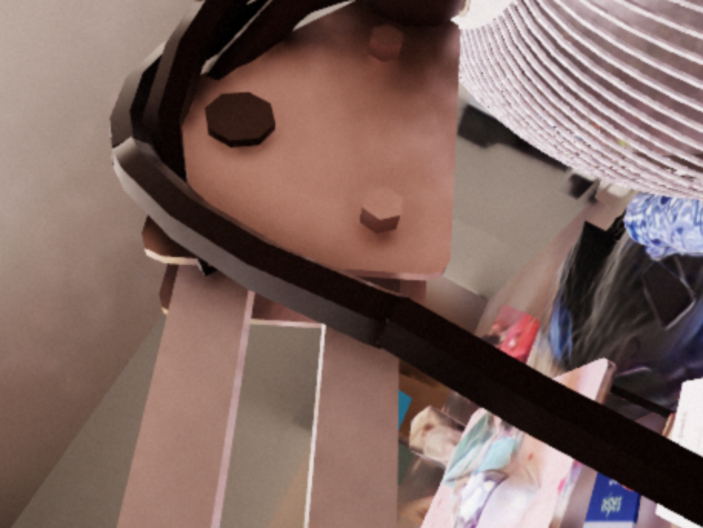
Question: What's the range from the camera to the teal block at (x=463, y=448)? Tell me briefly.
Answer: About 1199 mm from the camera.

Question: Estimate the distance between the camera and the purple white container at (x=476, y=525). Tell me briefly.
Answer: 848 mm from the camera.

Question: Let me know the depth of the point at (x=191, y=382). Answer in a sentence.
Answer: The point at (x=191, y=382) sits about 64 mm away.

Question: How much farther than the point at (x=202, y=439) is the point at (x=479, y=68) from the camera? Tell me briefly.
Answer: Estimated 108 mm.

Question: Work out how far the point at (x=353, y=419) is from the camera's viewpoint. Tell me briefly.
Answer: 64 mm, roughly.

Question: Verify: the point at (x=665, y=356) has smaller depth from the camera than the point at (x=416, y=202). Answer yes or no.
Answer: No.

